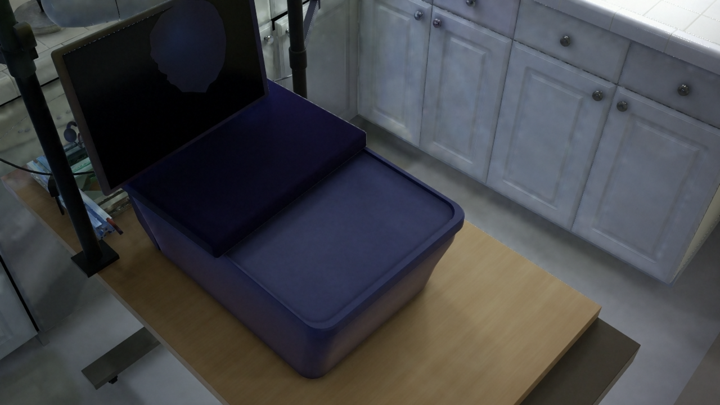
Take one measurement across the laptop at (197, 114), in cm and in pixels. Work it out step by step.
Real span ≈ 38.3 cm
Edge pixels: (125, 19), (274, 215)
Span in pixels = √((274 - 125)² + (215 - 19)²) = 246 px
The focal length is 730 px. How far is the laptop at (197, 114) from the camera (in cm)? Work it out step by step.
Depth = focal length × real span / span in pixels = 730 × 38.3 / 246 = 113.7 cm
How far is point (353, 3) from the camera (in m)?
2.545
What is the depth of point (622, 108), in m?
2.049
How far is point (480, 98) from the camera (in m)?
2.435
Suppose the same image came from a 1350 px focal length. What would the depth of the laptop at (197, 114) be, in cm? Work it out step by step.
Depth = focal length × real span / span in pixels = 1350 × 38.3 / 246 = 210.2 cm
